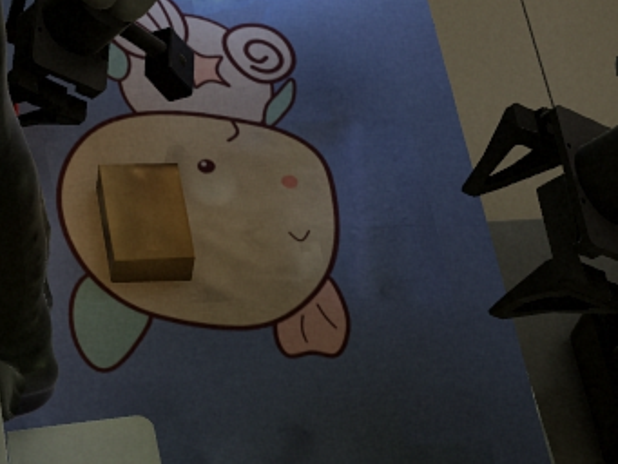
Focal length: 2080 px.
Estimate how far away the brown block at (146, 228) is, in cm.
163.9
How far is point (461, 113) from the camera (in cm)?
260.4
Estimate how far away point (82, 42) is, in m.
1.529
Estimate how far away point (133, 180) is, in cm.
159.3
